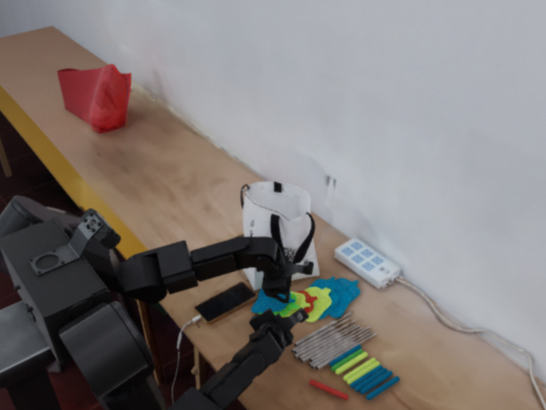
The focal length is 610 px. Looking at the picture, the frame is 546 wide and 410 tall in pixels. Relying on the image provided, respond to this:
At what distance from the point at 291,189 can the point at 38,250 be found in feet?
2.662

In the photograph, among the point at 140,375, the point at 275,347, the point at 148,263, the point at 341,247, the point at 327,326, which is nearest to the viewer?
the point at 140,375

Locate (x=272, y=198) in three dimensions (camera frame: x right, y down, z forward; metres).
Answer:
(-0.003, -0.020, 1.788)

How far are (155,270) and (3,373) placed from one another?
519 millimetres

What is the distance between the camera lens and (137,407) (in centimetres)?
105.1

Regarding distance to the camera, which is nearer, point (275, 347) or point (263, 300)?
point (275, 347)

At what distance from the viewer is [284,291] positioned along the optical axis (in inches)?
62.40

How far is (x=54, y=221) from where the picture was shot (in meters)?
1.190

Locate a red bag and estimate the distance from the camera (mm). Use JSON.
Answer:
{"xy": [85, 90], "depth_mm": 2623}

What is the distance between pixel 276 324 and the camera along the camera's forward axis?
4.847 ft

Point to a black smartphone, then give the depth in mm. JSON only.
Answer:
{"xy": [218, 310], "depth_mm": 1700}

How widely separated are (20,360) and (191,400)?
37.1cm

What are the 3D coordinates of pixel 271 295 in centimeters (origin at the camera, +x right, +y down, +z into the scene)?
(-0.5, 23.8, 159.8)

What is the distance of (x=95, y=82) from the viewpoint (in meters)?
2.586

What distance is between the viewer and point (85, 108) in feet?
8.587

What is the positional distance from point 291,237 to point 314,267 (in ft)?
0.621

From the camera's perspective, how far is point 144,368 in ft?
3.332

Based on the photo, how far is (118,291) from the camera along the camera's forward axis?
1.460 m

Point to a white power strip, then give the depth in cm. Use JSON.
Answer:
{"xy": [354, 259], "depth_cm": 182.7}

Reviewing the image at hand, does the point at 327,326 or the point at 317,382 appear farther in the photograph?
the point at 327,326
